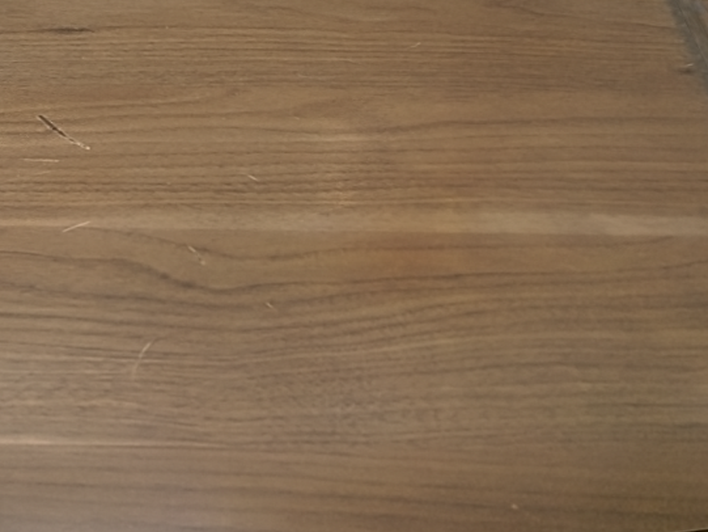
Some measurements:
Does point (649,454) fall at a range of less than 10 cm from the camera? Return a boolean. false
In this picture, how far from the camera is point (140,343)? 30.5 cm
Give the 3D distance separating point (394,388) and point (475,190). 11.8 cm
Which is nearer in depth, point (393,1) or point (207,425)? point (207,425)
